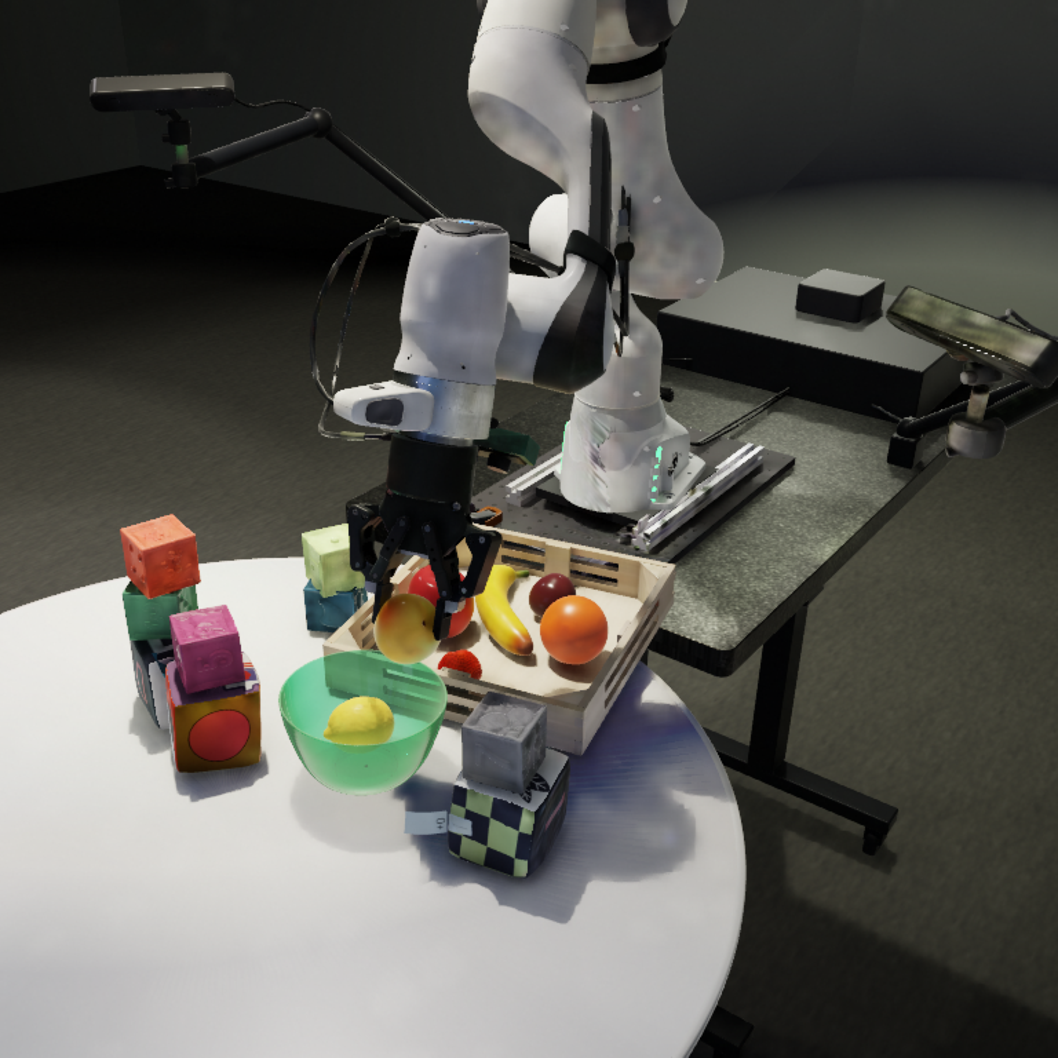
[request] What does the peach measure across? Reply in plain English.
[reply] Looks like 5.1 cm.
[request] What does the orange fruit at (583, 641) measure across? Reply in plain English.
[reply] Looks like 7.1 cm.
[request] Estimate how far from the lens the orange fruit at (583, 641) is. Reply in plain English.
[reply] 124.6 cm or so.
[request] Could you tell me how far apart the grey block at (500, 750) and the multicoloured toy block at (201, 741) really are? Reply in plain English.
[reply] Estimated: 30.4 cm.
